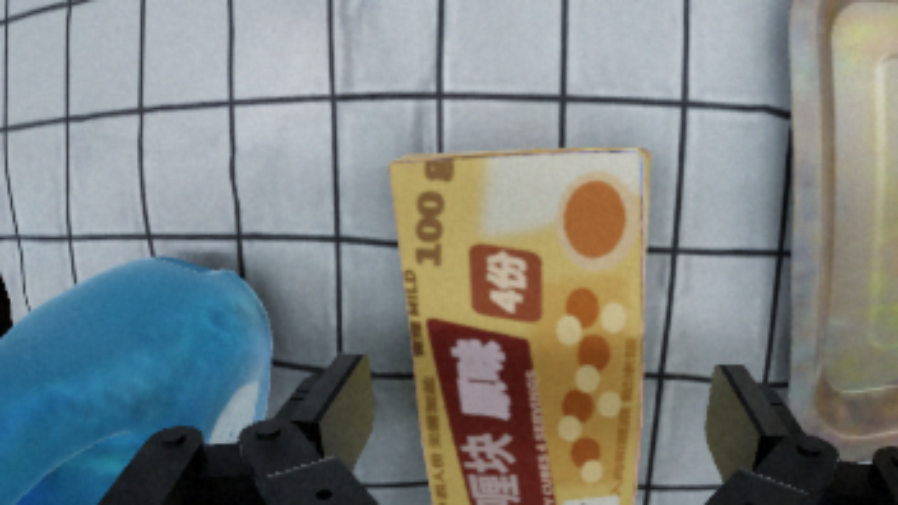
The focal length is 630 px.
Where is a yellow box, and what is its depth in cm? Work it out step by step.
Pixel: (496, 243)
Opposite edges: (410, 334), (642, 334)
Size in the image = 642 - 410 = 232 px
Actual size ≈ 7.0 cm
Depth = focal length · actual size / size in the image = 630 · 7.0 / 232 = 19.0 cm
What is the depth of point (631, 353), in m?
0.186
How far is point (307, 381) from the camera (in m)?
0.141
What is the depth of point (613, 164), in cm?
16.9
